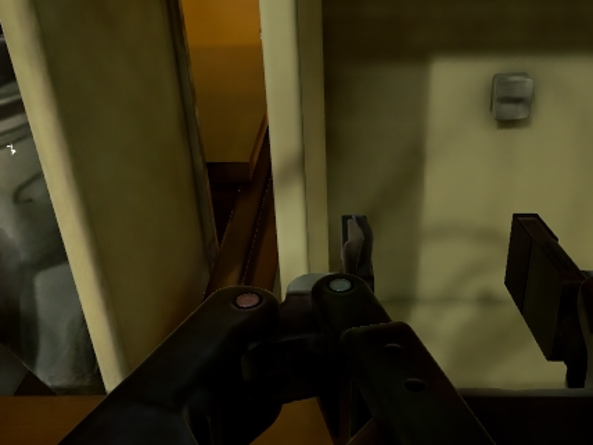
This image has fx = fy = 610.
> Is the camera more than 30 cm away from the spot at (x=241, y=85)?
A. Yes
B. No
A. Yes
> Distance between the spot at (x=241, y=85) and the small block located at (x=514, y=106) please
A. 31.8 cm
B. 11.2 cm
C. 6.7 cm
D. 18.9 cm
A. 31.8 cm
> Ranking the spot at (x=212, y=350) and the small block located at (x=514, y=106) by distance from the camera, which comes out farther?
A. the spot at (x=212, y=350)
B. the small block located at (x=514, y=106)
B. the small block located at (x=514, y=106)
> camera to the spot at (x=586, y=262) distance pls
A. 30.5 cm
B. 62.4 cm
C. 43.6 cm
C. 43.6 cm
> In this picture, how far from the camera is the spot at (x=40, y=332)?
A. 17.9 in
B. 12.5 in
B. 12.5 in
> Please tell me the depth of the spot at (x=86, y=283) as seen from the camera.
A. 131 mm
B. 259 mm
B. 259 mm
